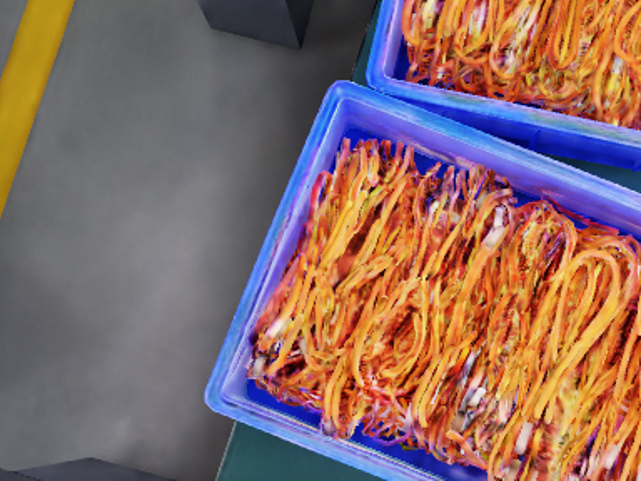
> I need to know which is nearer the camera, the surface at 406,443 or the surface at 234,241.
the surface at 406,443
> I need to know which is nearer the camera, the surface at 90,428 or the orange strands near 561,91.
the orange strands near 561,91
> I need to know which is nearer the camera, the surface at 378,253 or the surface at 134,194.
the surface at 378,253
